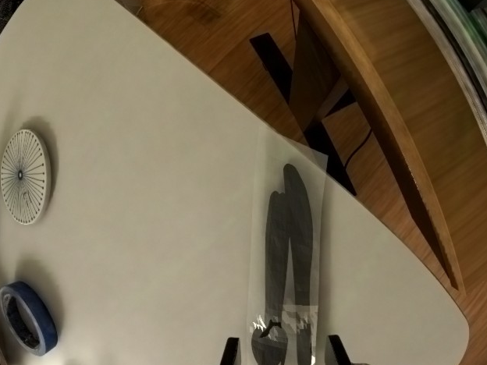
- if the hand moves 2 centimeters straight ahead, does it still fall short of the blue tape roll near (30,302)
- Yes
- Is the round white coaster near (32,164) on the left or right of the gripper as seen in the photo?
- Left, no doubt.
- Next target the wrapped grey cutlery near (286,306): what gripper-frame move gets the fingertips there?
- About 0.3 centimeters to the right, 0.9 centimeters up and 3.7 centimeters forward.
- Which horizontal and vertical shift centers the end effector on point (177,183)?
- Move 7.9 centimeters to the left and 9.5 centimeters up.
- How much more forward travel do the fingers need to be level with the round white coaster?
- About 5.6 centimeters, forward only.
- Left or right: which way must the jaws travel to line up with the blue tape roll near (30,302)?
- Hmm, left.
- Which direction, left or right, aligns the end effector with point (109,95)?
- Hmm, left.
- wrist view, how much up or down to line the jaws with the blue tape roll near (30,302)?
- Nudge it 4.5 centimeters down.
